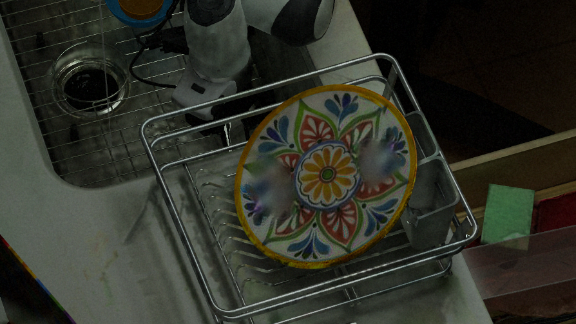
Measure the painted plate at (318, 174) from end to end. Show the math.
Real size ≈ 26.8 cm
Edges: (255, 246), (395, 106)
Size in the image = √((395 - 255)² + (246 - 106)²) = 198 px
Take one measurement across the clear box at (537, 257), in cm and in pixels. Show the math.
Real size ≈ 9.4 cm
Edges: (532, 234), (547, 299)
Size in the image = √((547 - 532)² + (299 - 234)²) = 67 px
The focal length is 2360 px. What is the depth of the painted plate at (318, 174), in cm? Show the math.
Distance = focal length × real size / size in the image = 2360 × 26.8 / 198 = 319.4 cm
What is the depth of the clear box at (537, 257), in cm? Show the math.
Distance = focal length × real size / size in the image = 2360 × 9.4 / 67 = 331.1 cm
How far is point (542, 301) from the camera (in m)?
3.365
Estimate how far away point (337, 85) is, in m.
3.252
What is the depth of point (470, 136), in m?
4.366
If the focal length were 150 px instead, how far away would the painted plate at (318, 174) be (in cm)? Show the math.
Distance = focal length × real size / size in the image = 150 × 26.8 / 198 = 20.3 cm
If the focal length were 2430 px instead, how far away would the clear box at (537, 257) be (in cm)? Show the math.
Distance = focal length × real size / size in the image = 2430 × 9.4 / 67 = 340.9 cm
